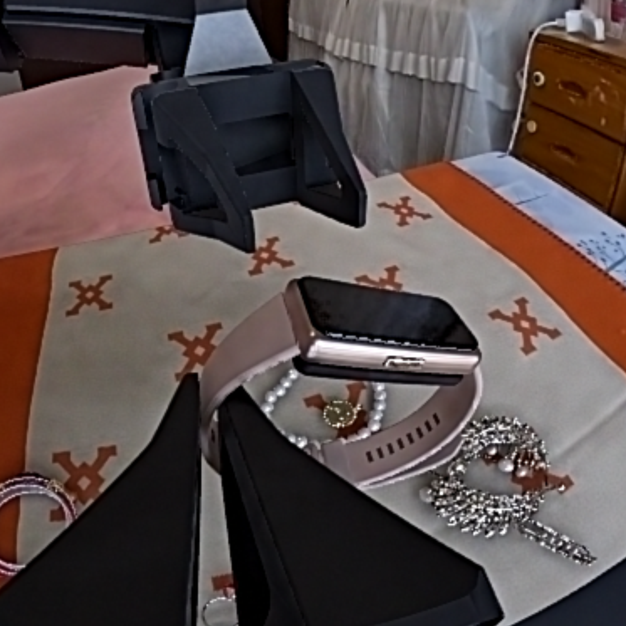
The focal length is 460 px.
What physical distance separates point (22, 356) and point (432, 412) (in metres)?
0.292

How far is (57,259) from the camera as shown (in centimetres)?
38.2

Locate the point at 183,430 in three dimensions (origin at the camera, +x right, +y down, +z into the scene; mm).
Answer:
(-20, 20, 73)

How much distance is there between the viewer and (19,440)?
23.8 cm

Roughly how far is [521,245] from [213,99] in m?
0.323

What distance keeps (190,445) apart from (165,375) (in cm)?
23.6

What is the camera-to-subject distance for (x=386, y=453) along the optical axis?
123 mm

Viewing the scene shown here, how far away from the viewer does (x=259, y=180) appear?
8.44 inches

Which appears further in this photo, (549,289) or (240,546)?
(549,289)

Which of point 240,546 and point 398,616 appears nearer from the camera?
point 398,616

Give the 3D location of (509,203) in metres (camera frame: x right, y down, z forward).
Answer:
(0.213, -0.099, 0.451)

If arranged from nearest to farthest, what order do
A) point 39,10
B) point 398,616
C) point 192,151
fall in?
point 398,616 < point 192,151 < point 39,10

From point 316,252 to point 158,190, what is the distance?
0.202 meters

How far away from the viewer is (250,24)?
7.35 inches

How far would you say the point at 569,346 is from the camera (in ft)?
0.999

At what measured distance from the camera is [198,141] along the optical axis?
0.503 feet

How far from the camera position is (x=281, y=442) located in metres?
0.072
